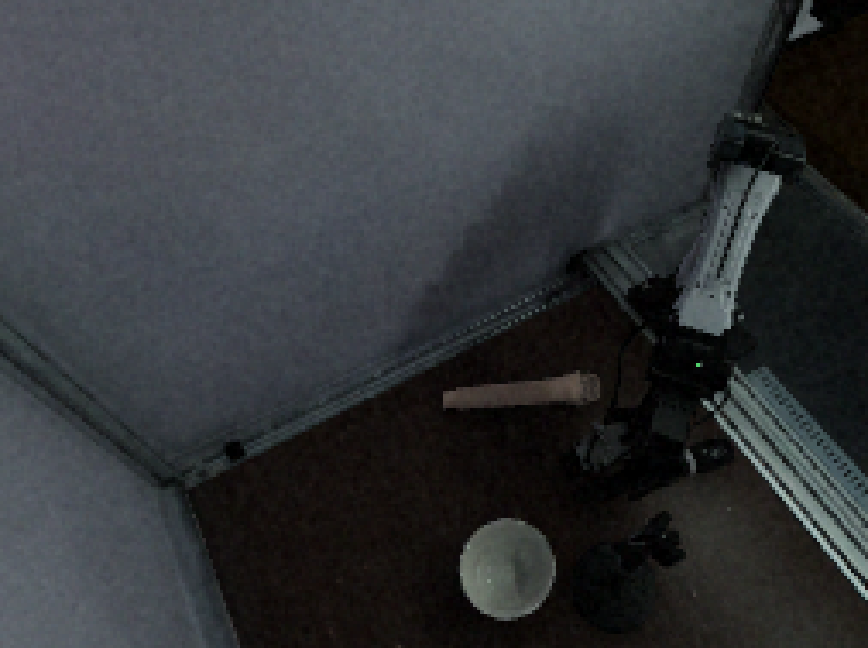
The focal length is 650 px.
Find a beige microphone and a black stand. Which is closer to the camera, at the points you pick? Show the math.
Beige microphone: at (588, 389), depth: about 96.5 cm
Black stand: at (595, 581), depth: about 84.0 cm
Depths: 84.0 < 96.5
Closer: black stand
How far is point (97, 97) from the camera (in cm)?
53.5
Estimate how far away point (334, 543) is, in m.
0.87
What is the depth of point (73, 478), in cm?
68.2
